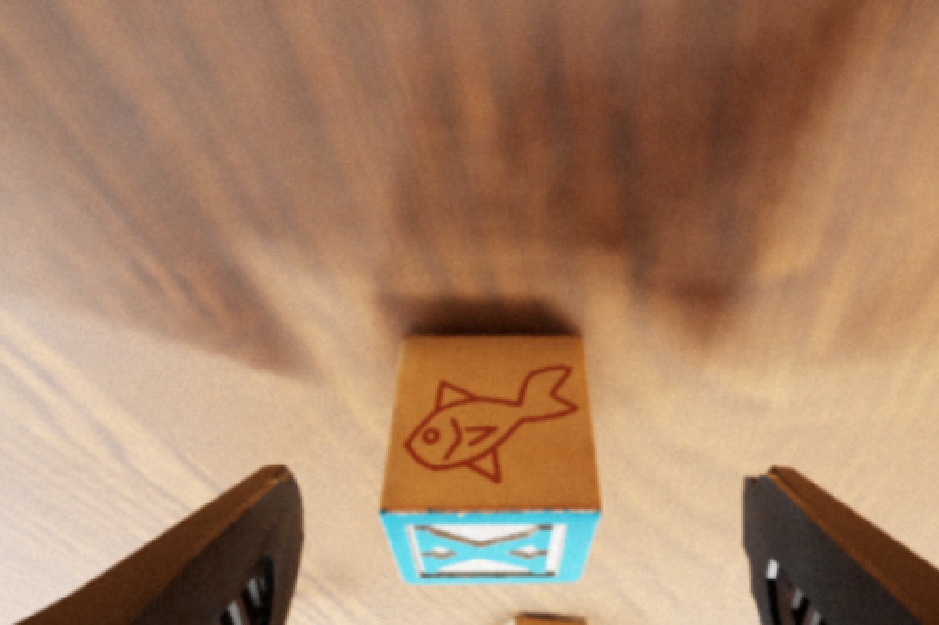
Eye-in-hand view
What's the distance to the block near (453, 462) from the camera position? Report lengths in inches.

3.5 in.

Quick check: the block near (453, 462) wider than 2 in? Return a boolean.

False

